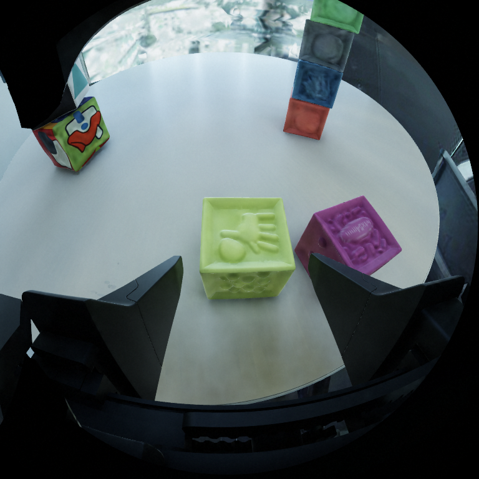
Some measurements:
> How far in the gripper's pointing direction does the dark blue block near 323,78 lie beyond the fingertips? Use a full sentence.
Projected onto the approach axis, the distance from the fingertips to the dark blue block near 323,78 comes to 0.150 metres.
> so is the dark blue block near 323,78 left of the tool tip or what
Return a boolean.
false
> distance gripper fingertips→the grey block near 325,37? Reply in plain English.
Distance from the fingertips to the grey block near 325,37: 0.253 metres.
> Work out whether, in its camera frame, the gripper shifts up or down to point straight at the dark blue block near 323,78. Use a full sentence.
Aiming the end effector at the dark blue block near 323,78 requires, in the camera image, a move up.
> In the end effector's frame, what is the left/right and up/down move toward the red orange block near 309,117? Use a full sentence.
Lining the jaws up with the red orange block near 309,117 requires a translation of 0.100 metres to the right and 0.108 metres up.
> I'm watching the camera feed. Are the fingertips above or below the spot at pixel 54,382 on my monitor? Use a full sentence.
The fingertips appear above the spot at pixel 54,382 in the image.
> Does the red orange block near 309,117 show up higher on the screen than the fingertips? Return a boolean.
True.
